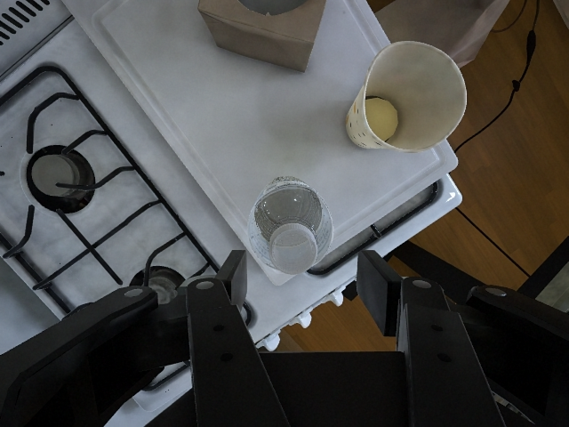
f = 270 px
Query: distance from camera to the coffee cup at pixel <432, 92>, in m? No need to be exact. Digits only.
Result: 0.26
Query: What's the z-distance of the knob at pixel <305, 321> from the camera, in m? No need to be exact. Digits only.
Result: 0.46
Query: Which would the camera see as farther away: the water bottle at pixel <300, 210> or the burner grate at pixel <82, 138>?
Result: burner grate
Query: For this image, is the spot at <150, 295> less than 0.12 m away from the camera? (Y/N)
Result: Y.
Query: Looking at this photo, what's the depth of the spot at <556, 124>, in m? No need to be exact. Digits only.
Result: 1.28
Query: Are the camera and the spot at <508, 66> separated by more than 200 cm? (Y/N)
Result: N.
